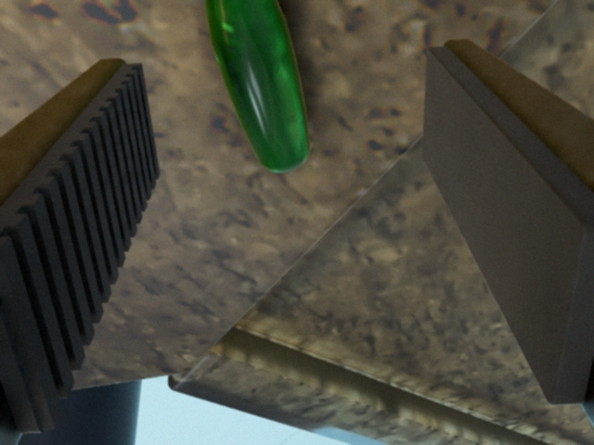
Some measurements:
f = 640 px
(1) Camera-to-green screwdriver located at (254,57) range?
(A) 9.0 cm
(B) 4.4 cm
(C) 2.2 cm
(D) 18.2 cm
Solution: D
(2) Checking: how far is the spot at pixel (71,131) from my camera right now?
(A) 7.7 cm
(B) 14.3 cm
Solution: A
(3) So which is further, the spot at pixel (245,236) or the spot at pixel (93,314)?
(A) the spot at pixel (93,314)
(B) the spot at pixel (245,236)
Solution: B
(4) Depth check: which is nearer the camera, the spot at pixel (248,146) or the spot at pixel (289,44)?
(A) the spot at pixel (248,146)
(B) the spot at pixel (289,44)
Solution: B
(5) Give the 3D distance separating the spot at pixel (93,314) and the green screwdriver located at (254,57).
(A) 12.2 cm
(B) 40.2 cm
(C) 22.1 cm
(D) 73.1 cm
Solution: A
